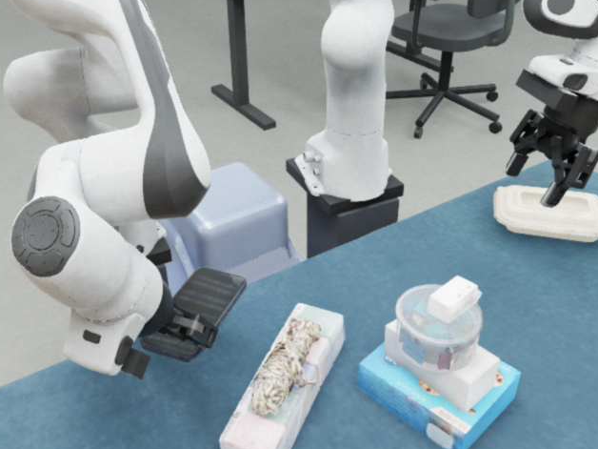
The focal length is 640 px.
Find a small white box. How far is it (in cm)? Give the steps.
Position in the image: (460, 301)
Edges: (432, 314), (474, 283)
Size in pixels = √((474 − 432)² + (314 − 283)²) = 52 px
Real size ≈ 6.7 cm
Depth = focal length × real size ÷ size in pixels = 640 × 6.7 ÷ 52 = 82.5 cm
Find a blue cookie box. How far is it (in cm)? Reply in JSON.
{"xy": [419, 397], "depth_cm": 83.4}
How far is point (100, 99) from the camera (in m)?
1.00
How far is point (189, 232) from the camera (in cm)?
129.0
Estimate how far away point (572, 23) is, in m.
0.84
